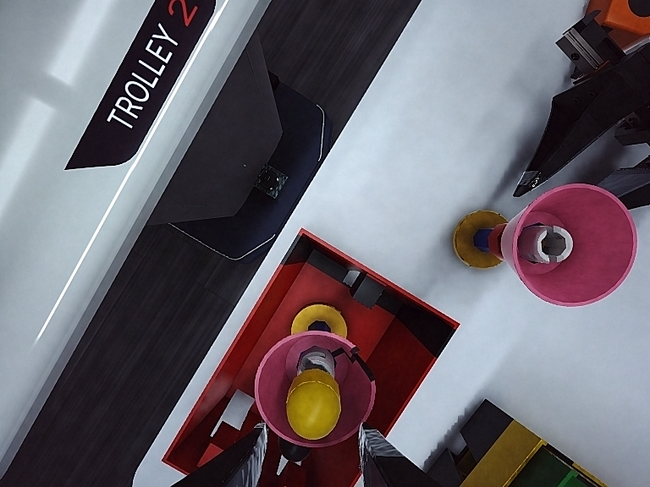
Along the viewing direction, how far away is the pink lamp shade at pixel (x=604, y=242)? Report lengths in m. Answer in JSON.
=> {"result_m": 0.16}
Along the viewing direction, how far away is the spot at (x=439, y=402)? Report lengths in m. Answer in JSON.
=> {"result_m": 0.25}
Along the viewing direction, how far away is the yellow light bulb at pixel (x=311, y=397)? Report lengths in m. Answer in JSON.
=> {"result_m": 0.13}
